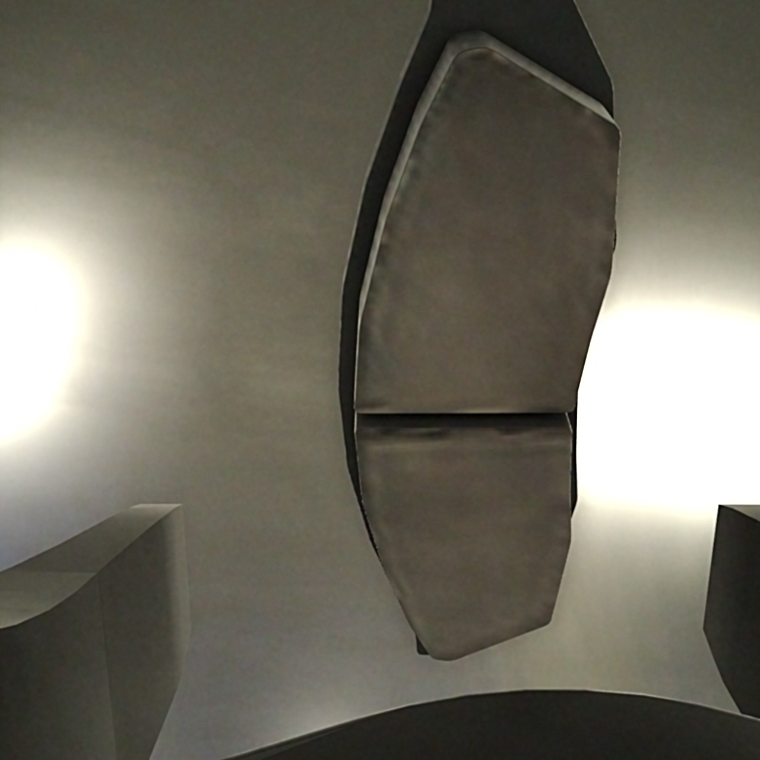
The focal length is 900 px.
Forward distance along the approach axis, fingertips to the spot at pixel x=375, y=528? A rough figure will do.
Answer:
1 cm
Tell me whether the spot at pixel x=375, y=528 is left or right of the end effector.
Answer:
Left
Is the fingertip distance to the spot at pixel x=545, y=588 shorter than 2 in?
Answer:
Yes
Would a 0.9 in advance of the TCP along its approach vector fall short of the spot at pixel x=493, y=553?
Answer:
No
